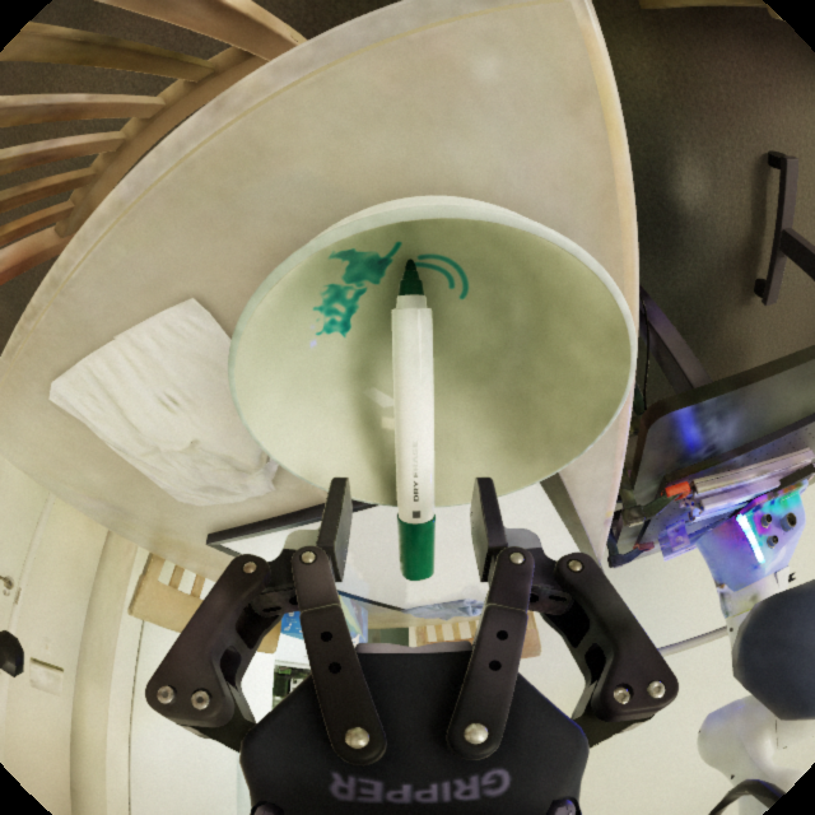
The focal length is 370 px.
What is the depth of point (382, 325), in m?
0.185
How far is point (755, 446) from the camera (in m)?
0.340
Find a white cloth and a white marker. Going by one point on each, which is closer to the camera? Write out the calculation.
White cloth: at (177, 443), depth ≈ 25.6 cm
White marker: at (409, 462), depth ≈ 16.4 cm
Comparison: 16.4 < 25.6
Answer: white marker
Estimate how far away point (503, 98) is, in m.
0.107
